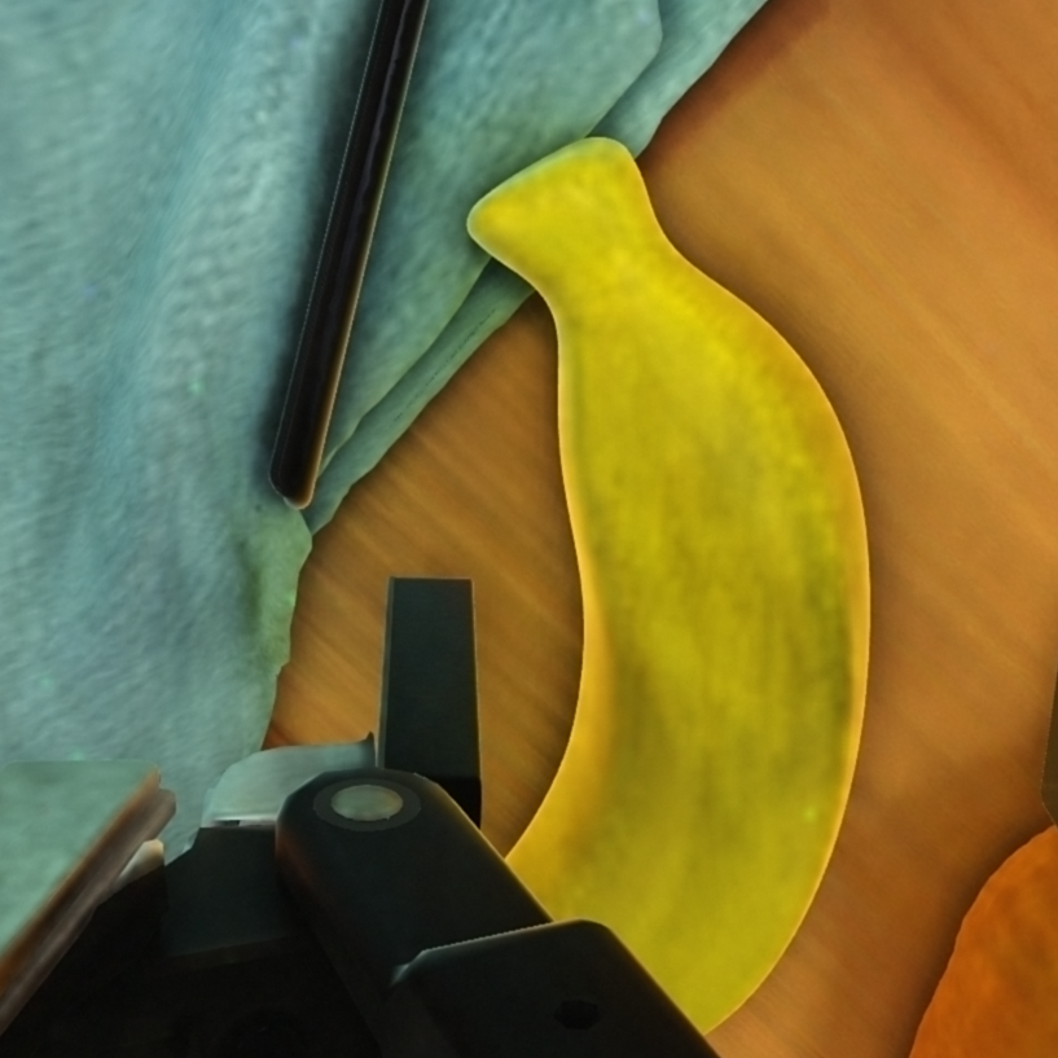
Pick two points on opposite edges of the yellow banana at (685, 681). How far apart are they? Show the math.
Physical span ≈ 7.6 cm
Endpoints: (658, 224), (706, 1033)
Apparent span = √((706 - 658)² + (1033 - 224)²) = 810 px
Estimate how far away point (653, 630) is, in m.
0.171
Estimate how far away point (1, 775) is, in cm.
12.0
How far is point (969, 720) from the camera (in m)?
0.206
